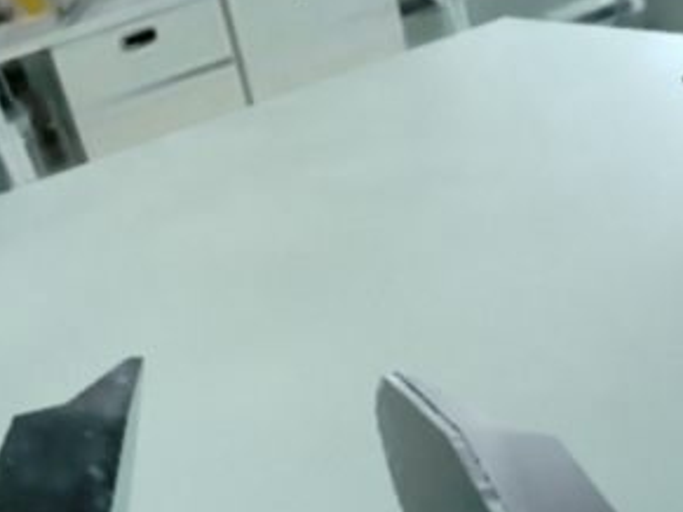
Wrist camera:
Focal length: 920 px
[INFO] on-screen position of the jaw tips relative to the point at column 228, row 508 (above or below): above
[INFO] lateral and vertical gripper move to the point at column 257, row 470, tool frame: 1.0 cm right, 9.8 cm down
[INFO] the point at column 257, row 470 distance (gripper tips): 18.2 cm
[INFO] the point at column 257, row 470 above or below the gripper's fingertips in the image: below
